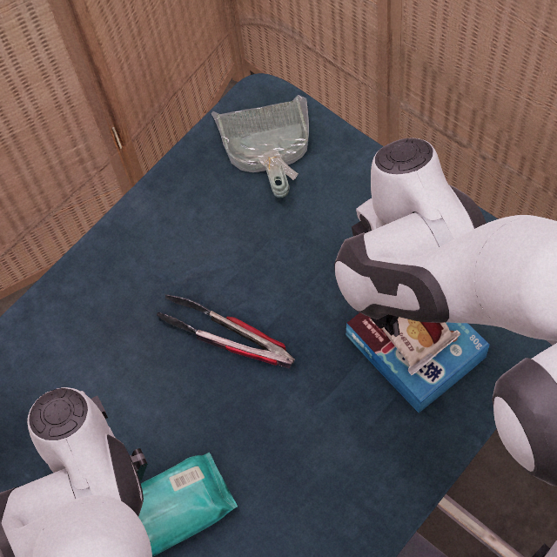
true distance the light green dustpan at (x=255, y=130) to pixel (x=17, y=0): 0.46 meters.
true distance pixel (x=396, y=349) to pixel (x=491, y=97): 0.74 meters.
true distance pixel (x=127, y=55) to pixel (x=54, y=109): 0.20 meters.
true distance pixel (x=493, y=179) to pixel (x=412, y=26): 0.42 meters.
